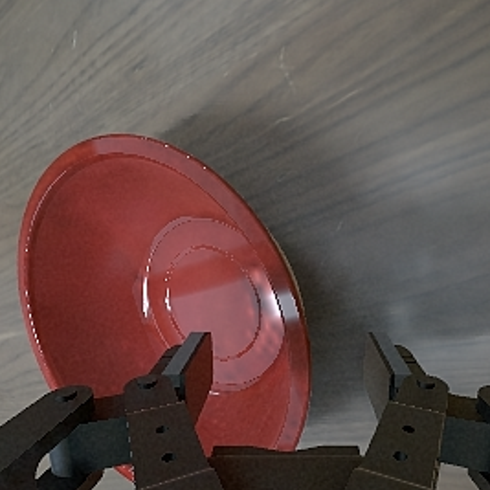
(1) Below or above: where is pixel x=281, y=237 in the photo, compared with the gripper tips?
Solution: above
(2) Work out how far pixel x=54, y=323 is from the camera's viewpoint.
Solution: 21.4 cm
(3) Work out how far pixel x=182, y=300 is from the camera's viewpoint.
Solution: 22.6 cm
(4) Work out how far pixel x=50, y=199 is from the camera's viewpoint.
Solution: 18.0 cm
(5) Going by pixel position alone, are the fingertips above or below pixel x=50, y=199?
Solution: below
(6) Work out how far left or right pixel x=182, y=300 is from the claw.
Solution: 6.0 cm left
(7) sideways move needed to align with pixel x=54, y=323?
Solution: 12.5 cm left
